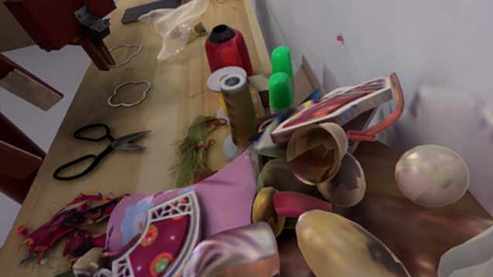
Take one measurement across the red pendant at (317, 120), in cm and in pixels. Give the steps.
Real size ≈ 7.8 cm
Opposite edges: (273, 142), (390, 85)
Size in the image = √((390 − 273)² + (142 − 85)²) = 130 px
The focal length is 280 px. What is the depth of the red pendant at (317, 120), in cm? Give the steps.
Depth = focal length × real size ÷ size in the image = 280 × 7.8 ÷ 130 = 16.8 cm
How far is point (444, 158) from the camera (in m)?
0.121
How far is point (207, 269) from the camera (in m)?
0.125
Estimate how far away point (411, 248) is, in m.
0.145
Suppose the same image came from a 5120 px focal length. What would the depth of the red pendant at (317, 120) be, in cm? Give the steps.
Depth = focal length × real size ÷ size in the image = 5120 × 7.8 ÷ 130 = 307.2 cm
